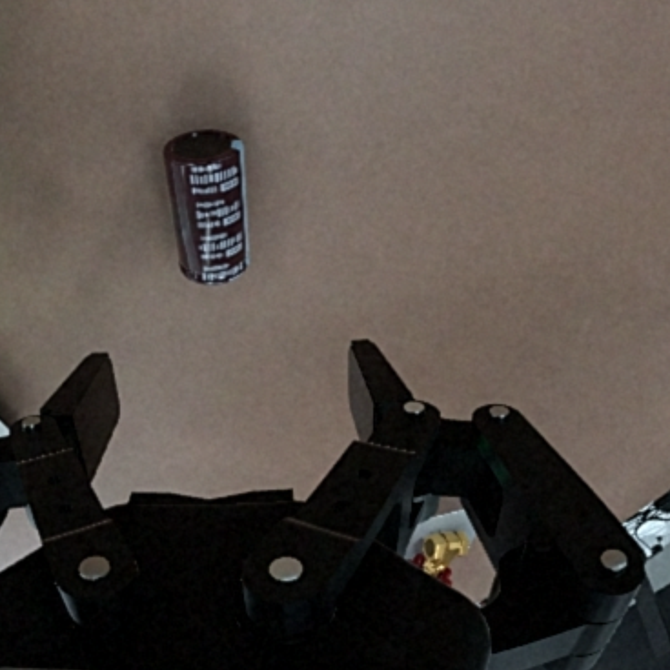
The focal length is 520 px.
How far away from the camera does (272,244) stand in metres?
0.254

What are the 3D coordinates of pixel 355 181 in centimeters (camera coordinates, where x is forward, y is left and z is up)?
(23.6, -1.0, 7.1)

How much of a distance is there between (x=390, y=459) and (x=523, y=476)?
2.6 centimetres

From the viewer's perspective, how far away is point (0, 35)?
0.496 ft

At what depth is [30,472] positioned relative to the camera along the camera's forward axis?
8.5 centimetres

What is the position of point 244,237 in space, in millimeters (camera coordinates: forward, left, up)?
(219, 38, 41)

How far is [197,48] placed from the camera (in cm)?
17.7

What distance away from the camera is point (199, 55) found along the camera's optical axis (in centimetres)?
17.9

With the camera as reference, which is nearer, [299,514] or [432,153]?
[299,514]

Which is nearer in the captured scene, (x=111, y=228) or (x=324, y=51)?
(x=324, y=51)

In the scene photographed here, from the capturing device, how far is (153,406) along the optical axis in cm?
33.1

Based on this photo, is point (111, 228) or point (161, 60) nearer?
point (161, 60)

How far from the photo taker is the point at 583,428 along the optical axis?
485 mm

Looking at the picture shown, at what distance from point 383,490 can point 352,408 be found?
0.237ft

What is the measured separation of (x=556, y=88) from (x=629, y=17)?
5.6 cm

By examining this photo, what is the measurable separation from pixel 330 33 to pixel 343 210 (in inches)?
3.41

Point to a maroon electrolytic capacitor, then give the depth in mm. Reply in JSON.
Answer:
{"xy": [204, 188], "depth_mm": 188}

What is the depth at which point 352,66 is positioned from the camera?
195 millimetres
